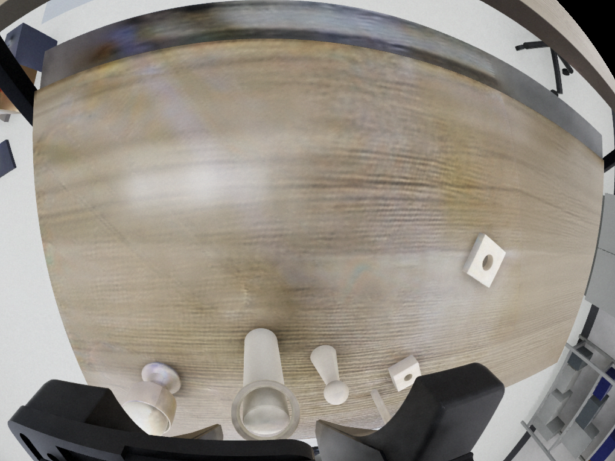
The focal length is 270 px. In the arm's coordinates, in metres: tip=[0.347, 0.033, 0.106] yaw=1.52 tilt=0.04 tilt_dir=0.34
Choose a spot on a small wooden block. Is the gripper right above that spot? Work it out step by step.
Small wooden block: at (407, 370)
Going straight down, the gripper lands at: (268, 418)
Gap right in the picture ≈ 0.143 m
Gap up in the picture ≈ -0.047 m, ignoring height (the point only appears above the landing spot because of the viewpoint)
Picture right, in the arm's axes = (cos(yaw), sin(yaw)) = (cos(1.52), sin(1.52)) = (0.051, 0.999)
Picture up, in the arm's axes = (-sin(yaw), cos(yaw)) = (-0.999, 0.051)
Move = gap right × picture right + gap up × picture up = 0.143 × (0.051, 0.999) + (-0.047) × (-0.999, 0.051) = (0.054, 0.140) m
Target = tip + move = (0.347, 0.033) + (0.054, 0.140) = (0.401, 0.173) m
Distance to move = √(0.054² + 0.140²) = 0.150 m
Lined up (within 0.02 m)? 0.150 ≥ 0.02, so no
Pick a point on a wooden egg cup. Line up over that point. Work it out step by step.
Wooden egg cup: at (150, 393)
Going straight down, the gripper lands at: (268, 418)
Gap right in the picture ≈ -0.097 m
Gap up in the picture ≈ -0.025 m, ignoring height (the point only appears above the landing spot because of the viewpoint)
Picture right, in the arm's axes = (cos(yaw), sin(yaw)) = (cos(1.52), sin(1.52)) = (0.051, 0.999)
Picture up, in the arm's axes = (-sin(yaw), cos(yaw)) = (-0.999, 0.051)
Move = gap right × picture right + gap up × picture up = -0.097 × (0.051, 0.999) + (-0.025) × (-0.999, 0.051) = (0.020, -0.098) m
Target = tip + move = (0.347, 0.033) + (0.020, -0.098) = (0.367, -0.065) m
Distance to move = √(0.020² + (-0.098)²) = 0.100 m
Lined up already (within 0.02 m)? 0.100 ≥ 0.02, so no
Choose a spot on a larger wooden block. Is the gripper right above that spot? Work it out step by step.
Larger wooden block: at (481, 242)
Going straight down, the gripper lands at: (268, 418)
Gap right in the picture ≈ 0.210 m
Gap up in the picture ≈ 0.084 m
Picture right, in the arm's axes = (cos(yaw), sin(yaw)) = (cos(1.52), sin(1.52)) = (0.051, 0.999)
Picture up, in the arm's axes = (-sin(yaw), cos(yaw)) = (-0.999, 0.051)
Move = gap right × picture right + gap up × picture up = 0.210 × (0.051, 0.999) + 0.084 × (-0.999, 0.051) = (-0.073, 0.214) m
Target = tip + move = (0.347, 0.033) + (-0.073, 0.214) = (0.274, 0.247) m
Distance to move = √((-0.073)² + 0.214²) = 0.226 m
Lined up (within 0.02 m)? 0.226 ≥ 0.02, so no
